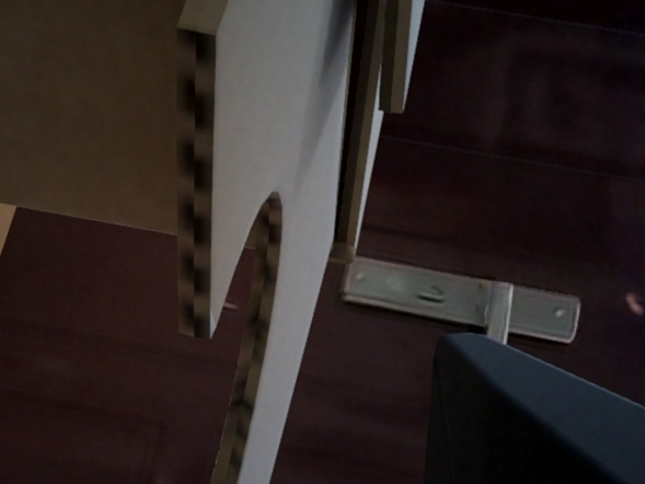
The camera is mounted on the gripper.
Work out how far the spot at column 598, row 331 is from the camera's viewpoint.
a) 3 ft
b) 6 ft
c) 2 ft
-> b
Between the spot at column 80, row 85 and the spot at column 598, row 331, what's the distance?
a) 6 ft
b) 3 ft
c) 10 ft
-> a
Tell me how far into the scene the spot at column 399, row 292 sits, measured from the camera.
a) 9 ft
b) 6 ft
c) 13 ft
d) 4 ft
-> b
i need the depth for the spot at column 126, row 364
a) 2 ft
b) 3 ft
c) 6 ft
d) 1 ft
-> c
Is the spot at column 177, row 168 more than 0.7 ft from where the picture was taken?
a) Yes
b) No
-> b
Looking at this photo, what's the depth of the spot at column 358, row 267?
a) 3 ft
b) 6 ft
-> b
